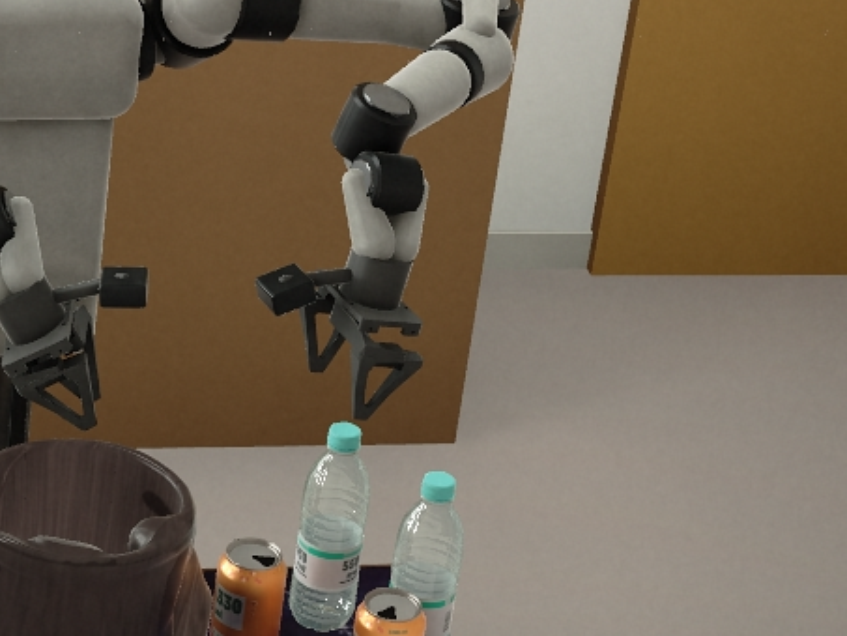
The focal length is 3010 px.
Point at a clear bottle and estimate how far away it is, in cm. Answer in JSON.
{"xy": [330, 590], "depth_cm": 290.7}
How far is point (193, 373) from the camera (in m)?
4.645
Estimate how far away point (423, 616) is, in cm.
278.7
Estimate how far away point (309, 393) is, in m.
4.705
